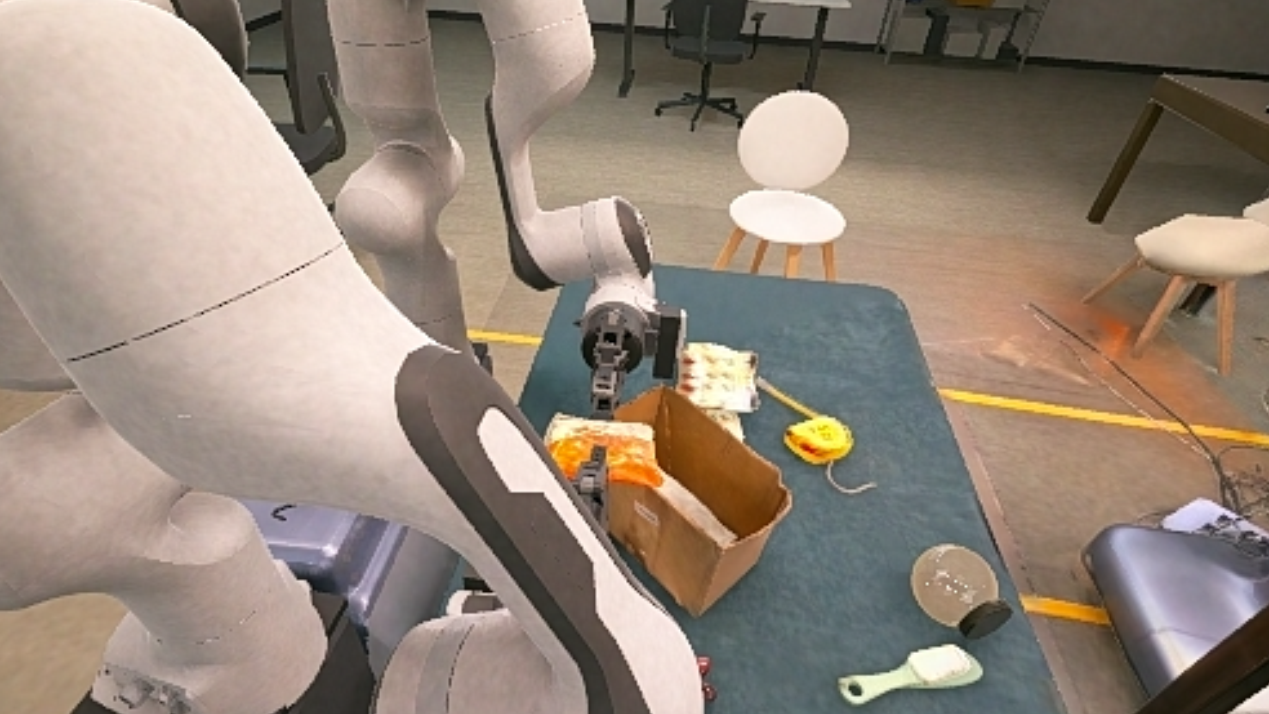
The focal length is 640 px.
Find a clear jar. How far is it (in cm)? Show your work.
Location: (958, 581)
Edge pixels: (918, 603), (983, 559)
Span in the image = √((983 - 918)² + (603 - 559)²) = 78 px
Real span ≈ 9.2 cm
Distance = focal length × real span / span in the image = 640 × 9.2 / 78 = 75.5 cm
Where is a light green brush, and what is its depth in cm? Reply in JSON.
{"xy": [940, 661], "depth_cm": 72.1}
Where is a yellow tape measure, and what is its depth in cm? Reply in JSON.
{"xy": [816, 444], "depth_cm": 96.1}
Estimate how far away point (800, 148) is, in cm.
236.1
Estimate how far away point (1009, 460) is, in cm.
204.1
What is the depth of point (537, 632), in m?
0.279
